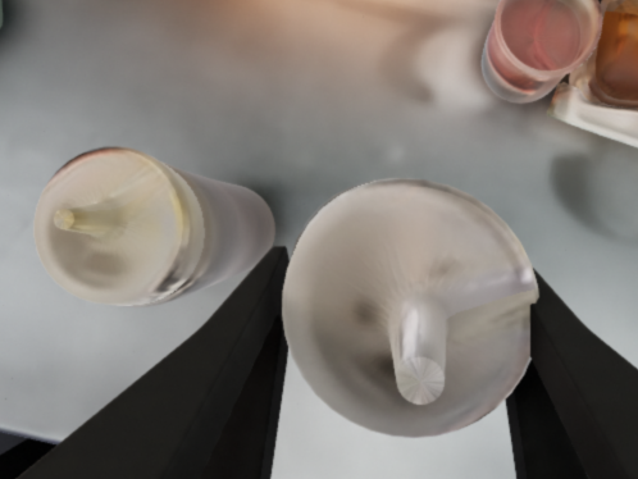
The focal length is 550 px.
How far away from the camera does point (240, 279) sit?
13.20 inches

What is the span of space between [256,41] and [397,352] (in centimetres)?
29.6

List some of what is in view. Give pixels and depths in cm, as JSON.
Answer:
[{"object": "squeeze bottle", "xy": [446, 284], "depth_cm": 9.2}, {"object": "small red sauce cup", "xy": [520, 58], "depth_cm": 27.2}]

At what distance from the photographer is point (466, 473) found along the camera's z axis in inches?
12.62

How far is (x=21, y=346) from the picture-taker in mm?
354

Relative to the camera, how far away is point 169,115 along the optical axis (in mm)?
338

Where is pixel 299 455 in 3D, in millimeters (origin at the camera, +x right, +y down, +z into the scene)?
(-9, 125, 334)

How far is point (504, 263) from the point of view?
0.306ft

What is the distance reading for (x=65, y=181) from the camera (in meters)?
0.183

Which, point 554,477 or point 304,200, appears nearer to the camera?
point 554,477

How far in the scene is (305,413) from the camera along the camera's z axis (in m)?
0.332

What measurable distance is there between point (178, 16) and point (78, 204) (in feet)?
0.656

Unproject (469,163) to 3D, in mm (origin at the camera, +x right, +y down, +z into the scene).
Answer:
(91, -46, 315)

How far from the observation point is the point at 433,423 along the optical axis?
10.0 cm

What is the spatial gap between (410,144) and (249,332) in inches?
9.60

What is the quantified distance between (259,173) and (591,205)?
198 millimetres
